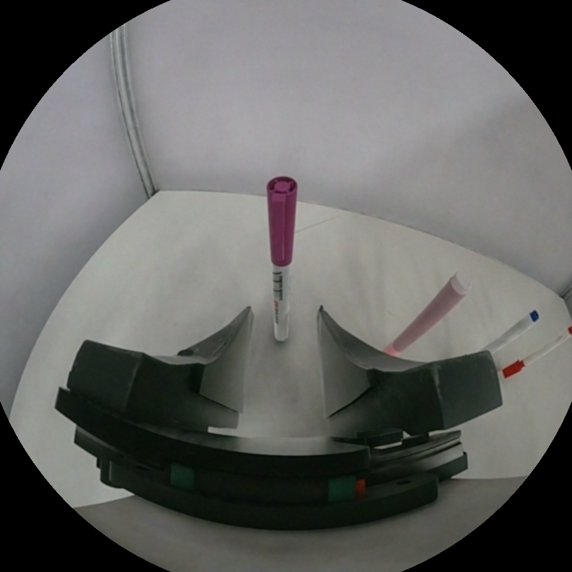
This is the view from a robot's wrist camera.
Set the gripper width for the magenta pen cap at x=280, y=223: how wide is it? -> approximately 0.011 m
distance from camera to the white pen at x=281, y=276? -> approximately 0.109 m
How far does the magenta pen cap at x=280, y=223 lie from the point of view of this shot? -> approximately 0.079 m
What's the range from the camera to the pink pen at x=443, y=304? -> approximately 0.087 m
